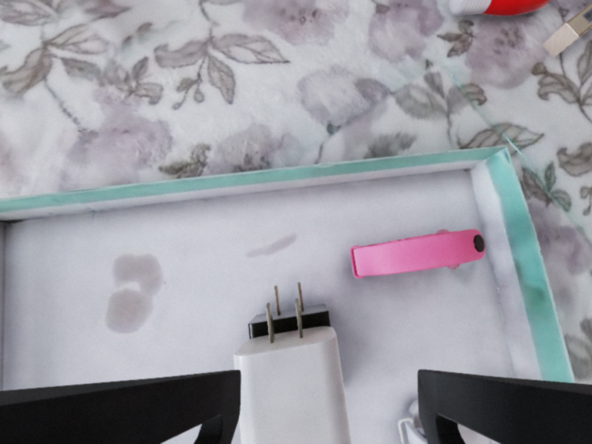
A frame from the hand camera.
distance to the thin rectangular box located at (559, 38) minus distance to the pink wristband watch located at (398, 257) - 54 mm.
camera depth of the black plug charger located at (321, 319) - 136 mm.
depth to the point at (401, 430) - 138 mm.
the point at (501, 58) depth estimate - 190 mm.
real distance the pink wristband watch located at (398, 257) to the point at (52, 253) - 194 mm.
